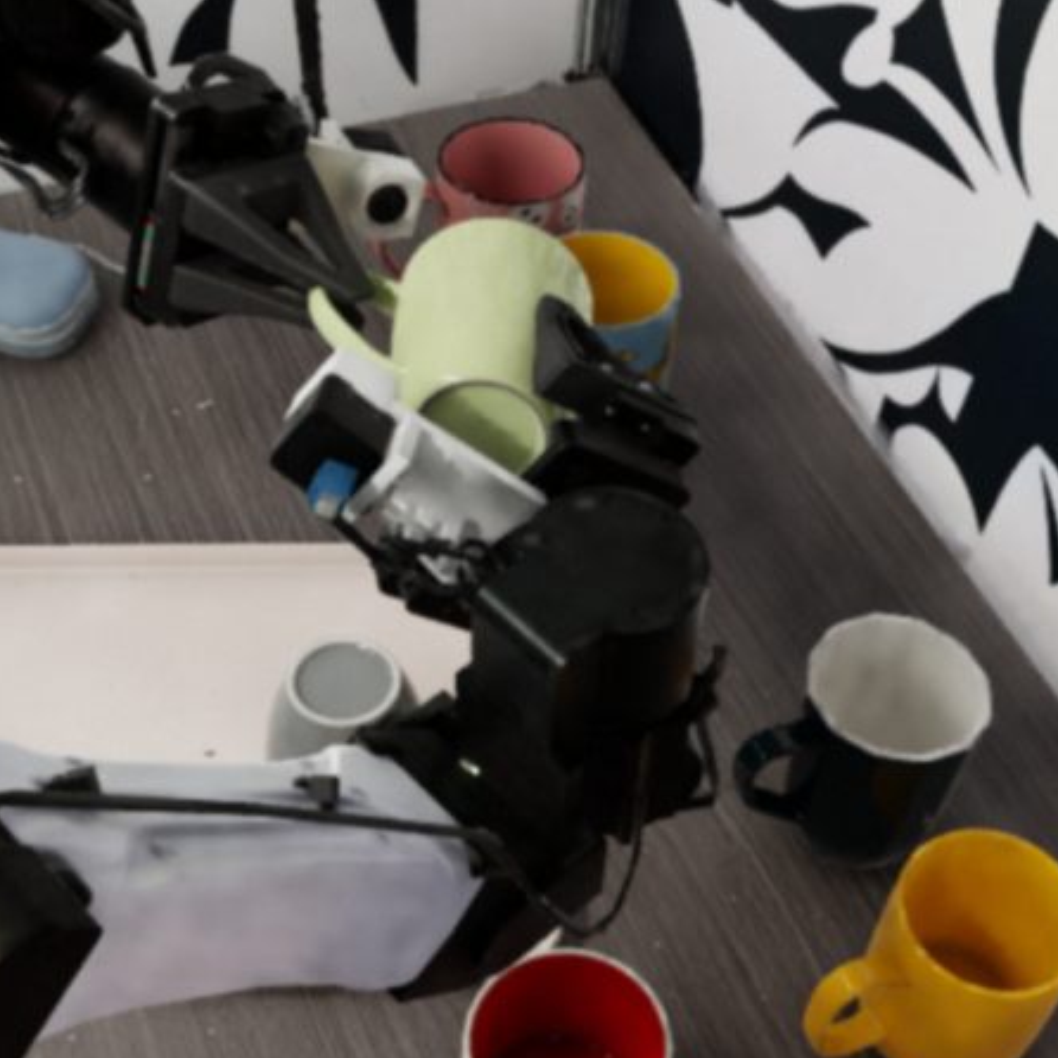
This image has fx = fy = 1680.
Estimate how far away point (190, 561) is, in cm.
92.0
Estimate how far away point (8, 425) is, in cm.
99.3
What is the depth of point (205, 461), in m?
0.984
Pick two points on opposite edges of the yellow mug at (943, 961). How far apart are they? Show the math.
Real size ≈ 8.3 cm
Edges: (880, 916), (1041, 1031)
Apparent size = √((1041 − 880)² + (1031 − 916)²) = 198 px
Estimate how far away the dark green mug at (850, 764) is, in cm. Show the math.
Real size ≈ 12.3 cm
Edges: (799, 839), (943, 631)
Apparent size = √((943 − 799)² + (839 − 631)²) = 253 px
Distance from the camera = focal length × real size ÷ apparent size = 1680 × 12.3 ÷ 253 = 81.7 cm
